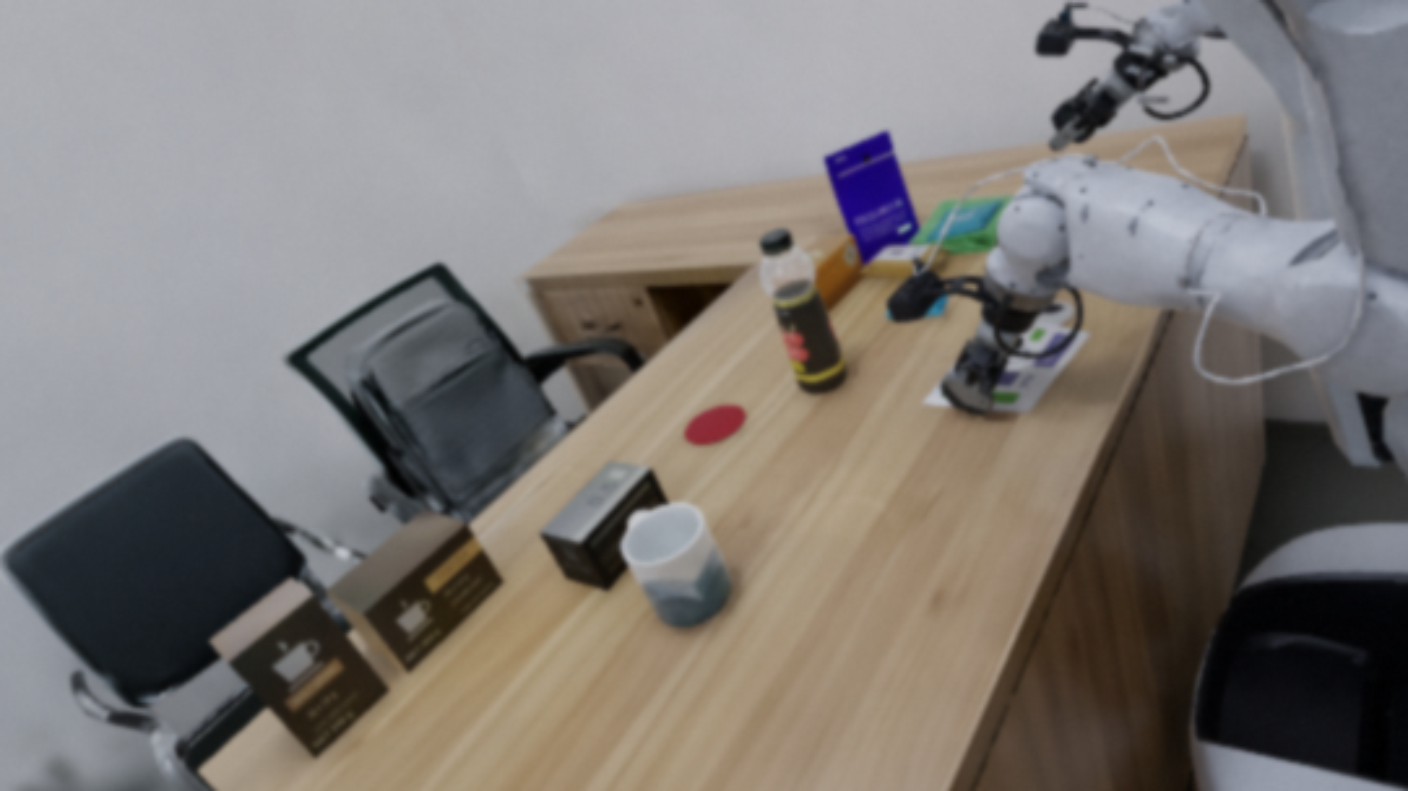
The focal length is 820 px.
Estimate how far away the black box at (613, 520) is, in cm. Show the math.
Actual span ≈ 15.4 cm
Endpoints: (562, 572), (655, 479)
Span in the image = √((655 − 562)² + (572 − 479)²) = 132 px
Depth = focal length × actual span / span in the image = 820 × 15.4 / 132 = 95.7 cm
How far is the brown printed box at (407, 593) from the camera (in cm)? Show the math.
Actual span ≈ 17.3 cm
Endpoints: (362, 637), (473, 531)
Span in the image = √((473 − 362)² + (637 − 531)²) = 153 px
Depth = focal length × actual span / span in the image = 820 × 17.3 / 153 = 92.7 cm
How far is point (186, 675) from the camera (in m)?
1.637
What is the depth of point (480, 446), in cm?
180.8
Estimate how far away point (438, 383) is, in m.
1.780
